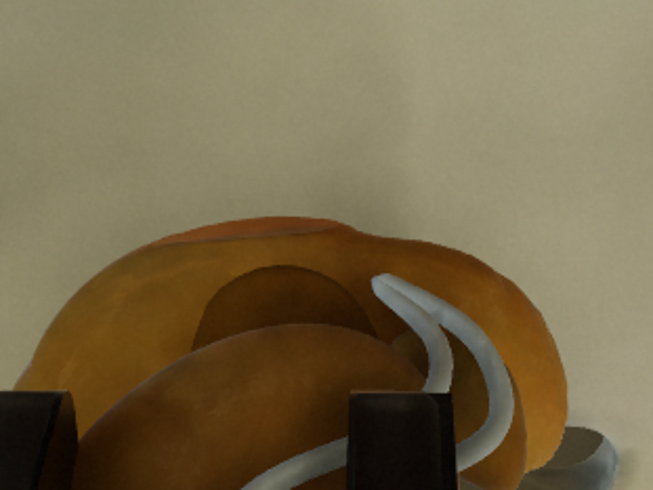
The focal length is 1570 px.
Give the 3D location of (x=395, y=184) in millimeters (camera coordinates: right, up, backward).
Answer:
(8, 7, -184)

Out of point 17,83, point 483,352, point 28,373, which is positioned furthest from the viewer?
point 17,83

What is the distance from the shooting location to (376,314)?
5.45 inches

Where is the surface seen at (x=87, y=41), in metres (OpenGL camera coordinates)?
(-0.027, 0.023, -0.175)

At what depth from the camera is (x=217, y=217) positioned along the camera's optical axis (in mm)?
186

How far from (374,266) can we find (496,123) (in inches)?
1.82

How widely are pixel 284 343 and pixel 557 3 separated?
0.071 m

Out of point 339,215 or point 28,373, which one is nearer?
point 28,373

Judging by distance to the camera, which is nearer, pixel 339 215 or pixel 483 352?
pixel 483 352

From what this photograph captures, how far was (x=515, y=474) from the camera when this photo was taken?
0.437 feet

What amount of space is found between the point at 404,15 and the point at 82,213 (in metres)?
0.045

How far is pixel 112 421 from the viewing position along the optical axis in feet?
0.380

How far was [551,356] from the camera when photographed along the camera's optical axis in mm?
152

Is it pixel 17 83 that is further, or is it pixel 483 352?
pixel 17 83

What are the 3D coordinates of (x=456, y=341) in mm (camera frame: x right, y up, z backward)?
(11, -8, -130)

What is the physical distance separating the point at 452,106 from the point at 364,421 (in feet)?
0.253

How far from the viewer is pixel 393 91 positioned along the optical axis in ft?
0.583

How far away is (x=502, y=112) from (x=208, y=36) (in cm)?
3.4

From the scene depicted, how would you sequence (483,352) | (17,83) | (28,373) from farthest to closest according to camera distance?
(17,83)
(28,373)
(483,352)

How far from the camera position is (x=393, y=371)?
0.120 metres

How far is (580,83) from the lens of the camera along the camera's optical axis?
0.177 meters

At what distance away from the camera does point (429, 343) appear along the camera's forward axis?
0.409 feet
